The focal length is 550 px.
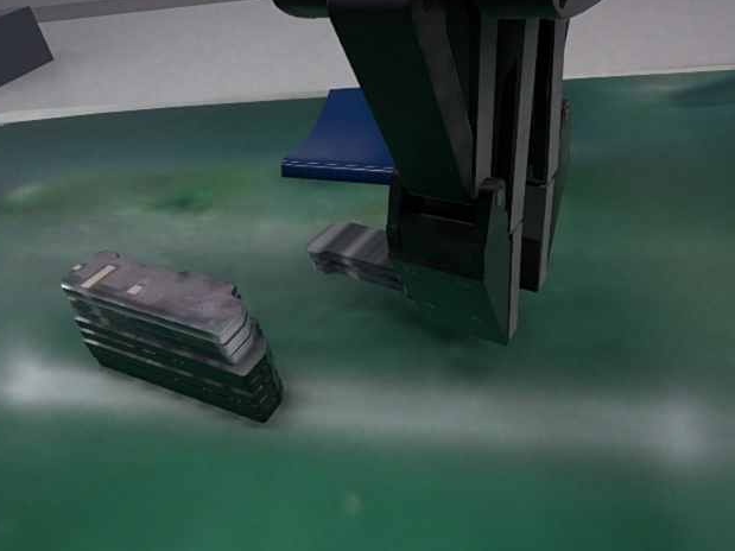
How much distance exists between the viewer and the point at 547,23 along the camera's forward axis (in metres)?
0.123

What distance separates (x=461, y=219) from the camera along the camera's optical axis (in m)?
0.138

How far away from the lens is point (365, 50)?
9.4cm

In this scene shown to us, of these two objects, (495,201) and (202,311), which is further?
(202,311)

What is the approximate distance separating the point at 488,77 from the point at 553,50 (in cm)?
2.7

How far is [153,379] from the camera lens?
0.587 feet

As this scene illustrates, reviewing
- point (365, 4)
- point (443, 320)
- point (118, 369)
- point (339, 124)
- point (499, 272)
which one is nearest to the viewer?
point (365, 4)

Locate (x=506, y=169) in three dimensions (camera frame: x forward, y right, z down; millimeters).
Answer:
(124, 31, -24)

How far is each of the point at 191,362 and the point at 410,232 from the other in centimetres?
7.6

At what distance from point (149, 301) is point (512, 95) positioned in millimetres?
114

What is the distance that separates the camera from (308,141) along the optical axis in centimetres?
32.7

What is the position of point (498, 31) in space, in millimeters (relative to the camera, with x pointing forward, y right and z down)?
(111, 26, -49)

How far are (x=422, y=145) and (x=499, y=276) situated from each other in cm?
4.2

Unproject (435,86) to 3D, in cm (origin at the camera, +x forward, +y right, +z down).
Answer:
(9.5, 1.2, -3.2)

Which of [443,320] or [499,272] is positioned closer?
[499,272]

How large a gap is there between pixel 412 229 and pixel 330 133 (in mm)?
221

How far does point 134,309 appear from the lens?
0.158 meters

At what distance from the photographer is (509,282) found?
0.470 ft

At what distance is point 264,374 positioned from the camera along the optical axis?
0.157 metres

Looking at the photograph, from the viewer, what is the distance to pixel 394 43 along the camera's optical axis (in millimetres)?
89

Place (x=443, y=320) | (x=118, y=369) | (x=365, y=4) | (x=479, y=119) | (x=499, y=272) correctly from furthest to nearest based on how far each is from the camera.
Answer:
1. (x=118, y=369)
2. (x=443, y=320)
3. (x=499, y=272)
4. (x=479, y=119)
5. (x=365, y=4)
